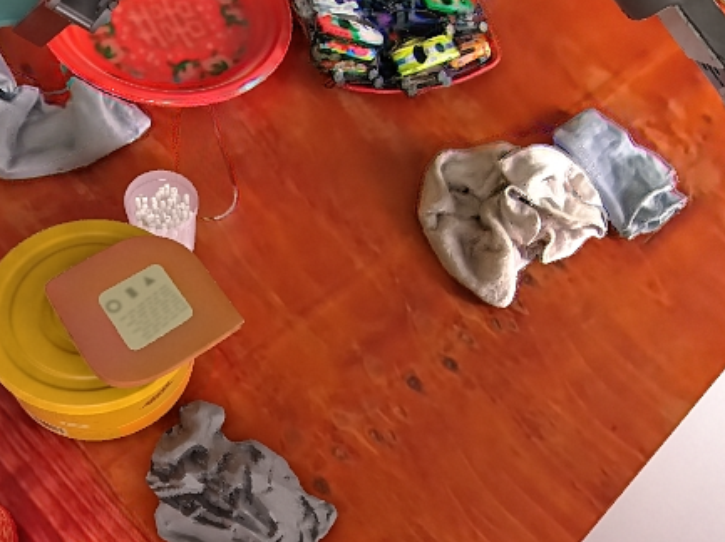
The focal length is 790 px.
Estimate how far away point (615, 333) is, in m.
0.760
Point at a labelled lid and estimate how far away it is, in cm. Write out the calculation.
Location: (156, 288)
Opposite edges: (75, 347), (205, 269)
Size in the image = sqrt((205 - 75)^2 + (347 - 269)^2) = 152 px
Actual size ≈ 10.0 cm
Distance from the camera = focal length * actual size / size in the image = 790 * 10.0 / 152 = 52.0 cm
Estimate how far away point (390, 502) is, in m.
0.629
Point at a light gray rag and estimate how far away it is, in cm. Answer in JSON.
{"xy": [20, 122], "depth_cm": 68.0}
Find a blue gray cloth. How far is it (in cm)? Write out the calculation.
Location: (650, 201)
Opposite edges: (566, 122), (666, 222)
Size in the image = sqrt((666 - 566)^2 + (222 - 122)^2) = 141 px
Actual size ≈ 15.0 cm
Distance from the camera = focal length * actual size / size in the image = 790 * 15.0 / 141 = 84.0 cm
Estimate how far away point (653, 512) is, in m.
1.516
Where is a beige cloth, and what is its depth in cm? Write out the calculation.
Location: (449, 196)
Opposite edges: (423, 229), (510, 223)
Size in the image = sqrt((510 - 423)^2 + (229 - 223)^2) = 87 px
Actual size ≈ 8.2 cm
Distance from the camera = focal length * actual size / size in the image = 790 * 8.2 / 87 = 74.5 cm
